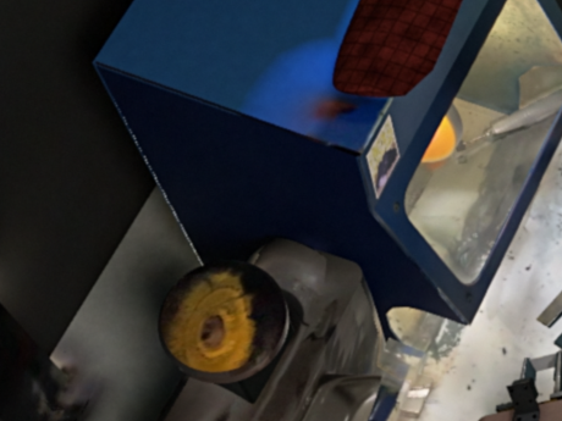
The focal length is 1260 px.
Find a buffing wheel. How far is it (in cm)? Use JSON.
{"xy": [200, 317], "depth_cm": 131.9}
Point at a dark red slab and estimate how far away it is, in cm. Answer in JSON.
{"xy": [397, 42], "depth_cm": 121.8}
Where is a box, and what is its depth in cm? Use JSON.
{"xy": [15, 409], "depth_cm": 154.7}
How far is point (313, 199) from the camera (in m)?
1.334
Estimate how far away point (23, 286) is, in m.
1.567
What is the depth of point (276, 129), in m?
1.231
